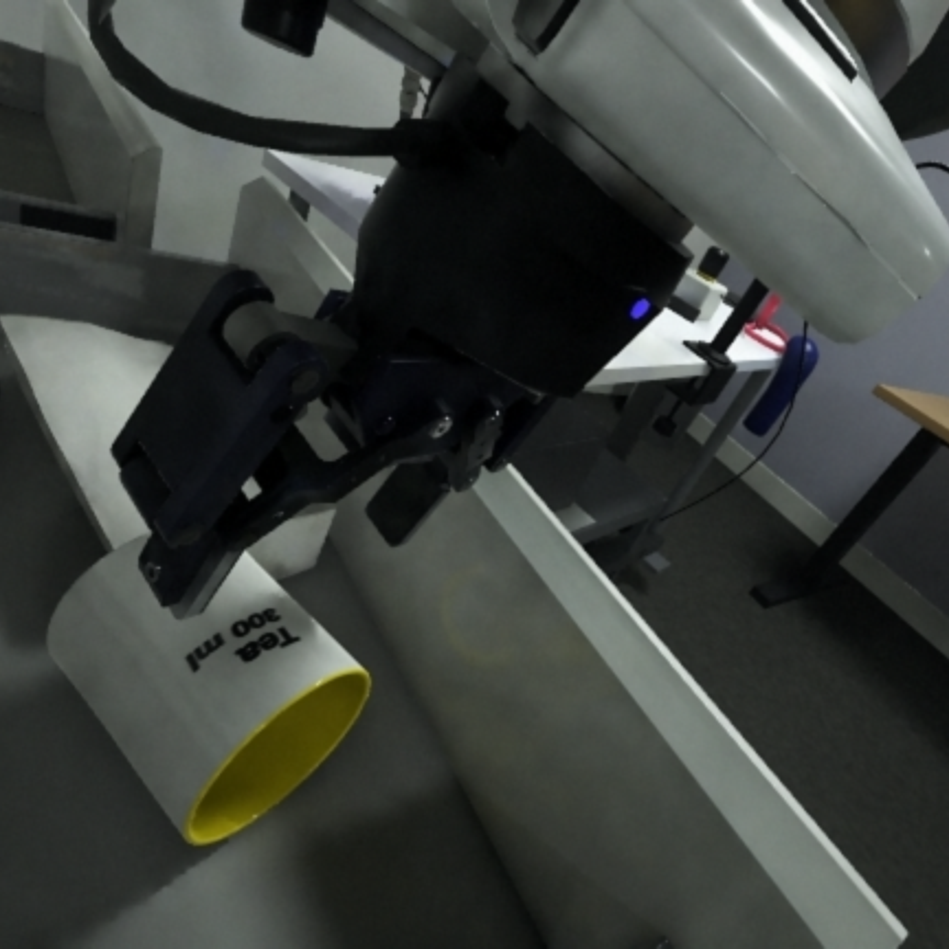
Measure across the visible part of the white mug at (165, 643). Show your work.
True size ≈ 12.3 cm
Endpoints: (90, 568), (302, 781)
Size in pixels = √((302 − 90)² + (781 − 568)²) = 301 px
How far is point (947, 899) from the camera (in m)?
1.347
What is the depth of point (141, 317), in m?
0.495
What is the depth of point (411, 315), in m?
0.146
